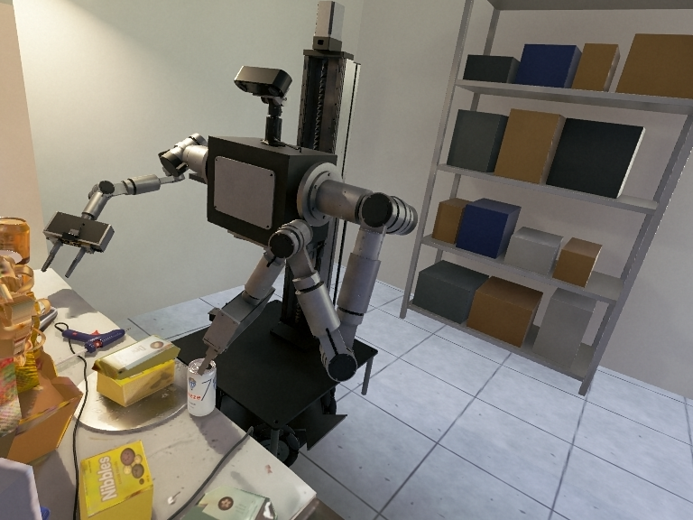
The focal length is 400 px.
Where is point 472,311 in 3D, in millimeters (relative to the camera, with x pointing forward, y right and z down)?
(2204, 701, 289)

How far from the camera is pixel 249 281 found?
0.729 meters

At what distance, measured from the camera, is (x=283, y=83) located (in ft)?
2.895

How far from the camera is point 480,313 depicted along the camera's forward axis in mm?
2180

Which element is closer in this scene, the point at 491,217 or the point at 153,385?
the point at 153,385

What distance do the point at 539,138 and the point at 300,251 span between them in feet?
5.209

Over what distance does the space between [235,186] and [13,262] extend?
48.7 cm

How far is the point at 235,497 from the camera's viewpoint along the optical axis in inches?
24.82

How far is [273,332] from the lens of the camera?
136.6cm

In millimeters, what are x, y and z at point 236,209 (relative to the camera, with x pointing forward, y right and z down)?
(1008, -279, -127)

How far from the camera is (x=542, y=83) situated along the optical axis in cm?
180.3

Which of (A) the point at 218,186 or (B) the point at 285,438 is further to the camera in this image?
(B) the point at 285,438

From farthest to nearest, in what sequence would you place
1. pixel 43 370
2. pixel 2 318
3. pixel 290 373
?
pixel 290 373, pixel 43 370, pixel 2 318

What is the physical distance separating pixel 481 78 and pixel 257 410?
1789mm

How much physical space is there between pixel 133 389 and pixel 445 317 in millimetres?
1780

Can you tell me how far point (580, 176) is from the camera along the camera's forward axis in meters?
1.828

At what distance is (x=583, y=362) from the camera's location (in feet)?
6.735
